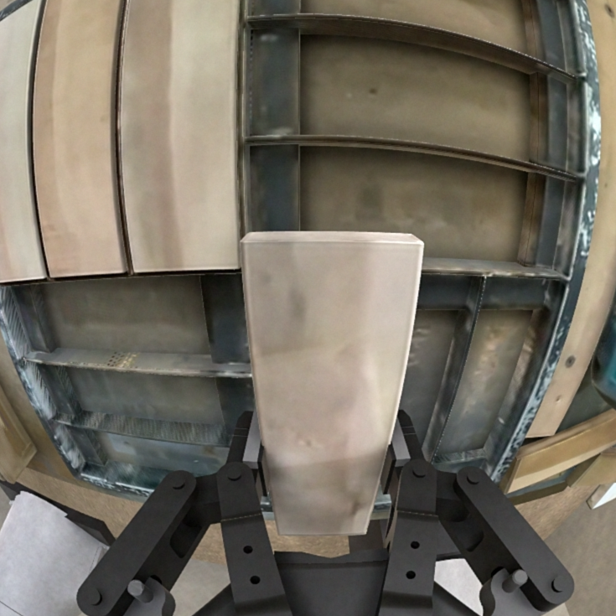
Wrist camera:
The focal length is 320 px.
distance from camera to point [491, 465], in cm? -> 17 centimetres
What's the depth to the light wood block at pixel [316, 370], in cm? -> 9 centimetres
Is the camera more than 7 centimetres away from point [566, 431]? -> Yes
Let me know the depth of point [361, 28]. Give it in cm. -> 9 centimetres
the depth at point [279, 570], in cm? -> 6 centimetres
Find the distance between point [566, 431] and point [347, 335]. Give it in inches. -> 9 inches
